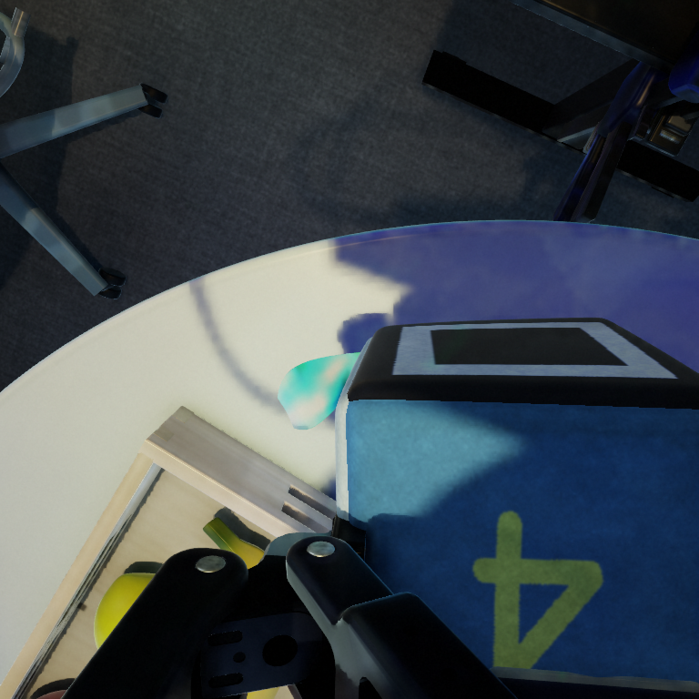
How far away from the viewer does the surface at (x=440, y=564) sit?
0.13 m.
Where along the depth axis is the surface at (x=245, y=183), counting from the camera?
1.37 m.
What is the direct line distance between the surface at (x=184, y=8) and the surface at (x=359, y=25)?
0.35 m.
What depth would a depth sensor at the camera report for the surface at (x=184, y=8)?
1.30 m.
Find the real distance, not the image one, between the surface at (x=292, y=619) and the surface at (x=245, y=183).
1.34 m.
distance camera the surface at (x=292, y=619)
0.11 m.
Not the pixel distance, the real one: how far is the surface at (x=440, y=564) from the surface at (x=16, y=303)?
1.55 m.
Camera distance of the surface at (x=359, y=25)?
1.29 m.
